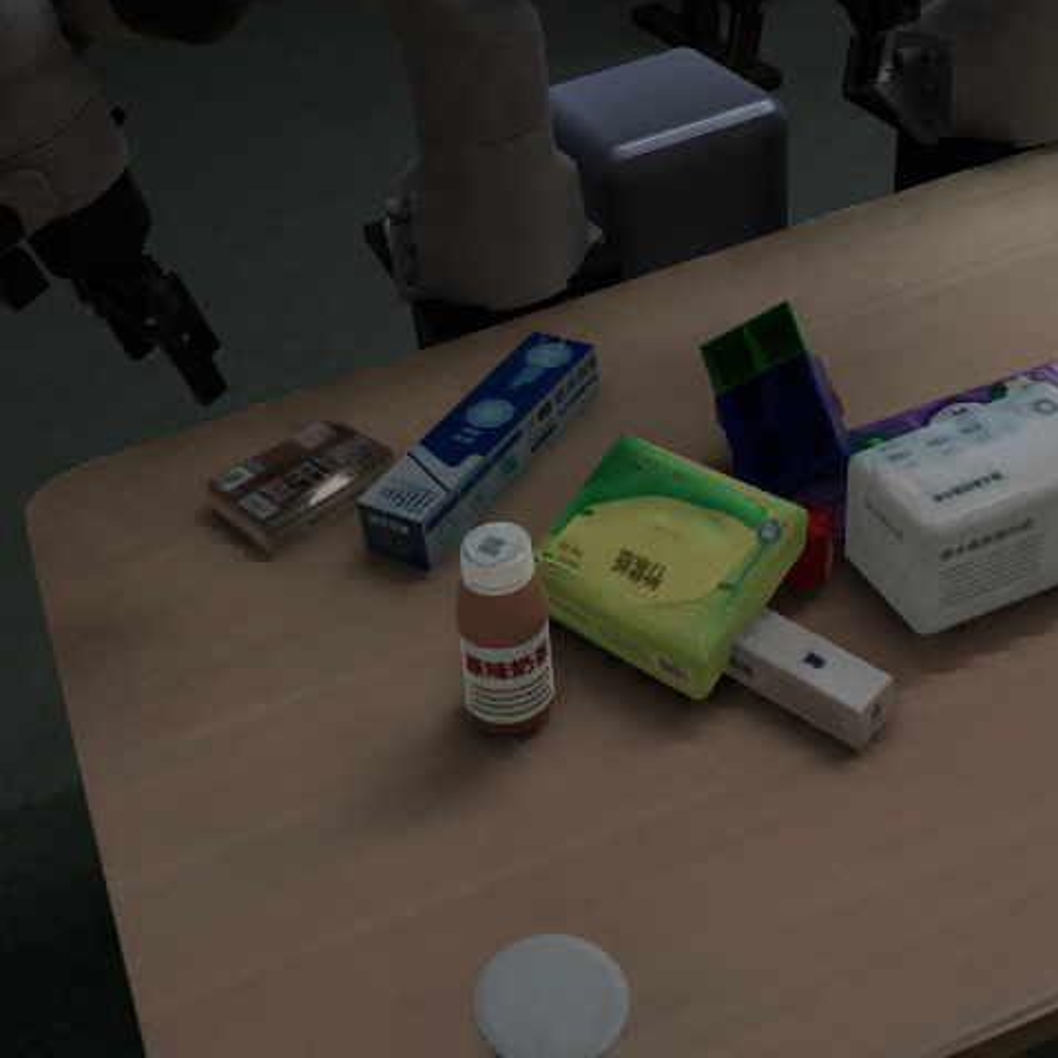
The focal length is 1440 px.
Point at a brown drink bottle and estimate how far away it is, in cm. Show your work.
Location: (490, 642)
Endpoints: (458, 655), (550, 646)
Size in the image = sqrt((550 - 458)^2 + (655 - 646)^2) = 92 px
Real size ≈ 5.2 cm
Depth = focal length * real size / size in the image = 1440 * 5.2 / 92 = 81.4 cm
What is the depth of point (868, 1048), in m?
0.65
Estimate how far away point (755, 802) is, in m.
0.77
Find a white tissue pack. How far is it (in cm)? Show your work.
Location: (1023, 525)
Endpoints: (945, 418), (1014, 601)
Size in the image = sqrt((1014 - 945)^2 + (601 - 418)^2) = 196 px
Real size ≈ 11.6 cm
Depth = focal length * real size / size in the image = 1440 * 11.6 / 196 = 85.2 cm
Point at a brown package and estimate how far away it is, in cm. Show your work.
Location: (315, 457)
Endpoints: (232, 523), (369, 437)
Size in the image = sqrt((369 - 232)^2 + (523 - 437)^2) = 162 px
Real size ≈ 11.8 cm
Depth = focal length * real size / size in the image = 1440 * 11.8 / 162 = 104.9 cm
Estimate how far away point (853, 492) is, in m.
0.87
